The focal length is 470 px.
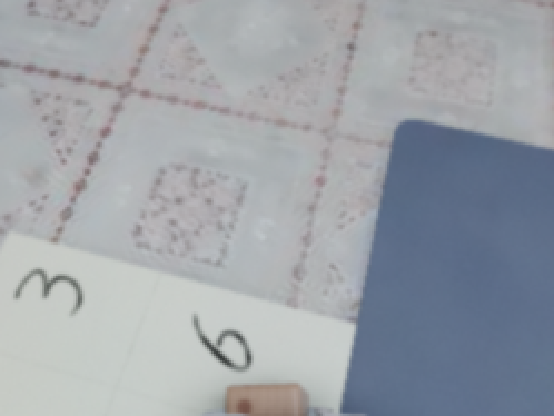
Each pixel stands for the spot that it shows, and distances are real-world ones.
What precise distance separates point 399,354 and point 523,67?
8.09 inches

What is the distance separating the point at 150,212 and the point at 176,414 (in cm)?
10.5

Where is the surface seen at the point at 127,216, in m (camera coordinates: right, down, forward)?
(-0.084, 0.004, 0.258)

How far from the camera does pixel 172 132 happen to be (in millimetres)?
281

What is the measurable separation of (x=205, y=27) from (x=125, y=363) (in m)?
0.218

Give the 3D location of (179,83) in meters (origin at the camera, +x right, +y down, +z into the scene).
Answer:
(-0.063, -0.080, 0.295)

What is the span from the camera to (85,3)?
0.322m

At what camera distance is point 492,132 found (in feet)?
0.928

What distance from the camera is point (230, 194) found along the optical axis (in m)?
0.264

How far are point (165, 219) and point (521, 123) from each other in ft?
0.724

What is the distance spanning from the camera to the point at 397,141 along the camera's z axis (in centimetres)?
27.6

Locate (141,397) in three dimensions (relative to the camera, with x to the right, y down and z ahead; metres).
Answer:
(-0.064, 0.088, 0.220)

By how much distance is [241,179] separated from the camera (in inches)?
10.57

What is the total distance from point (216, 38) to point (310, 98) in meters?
0.079

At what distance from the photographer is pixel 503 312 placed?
0.777ft

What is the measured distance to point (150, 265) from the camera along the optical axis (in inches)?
9.74

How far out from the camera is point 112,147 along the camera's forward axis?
276mm
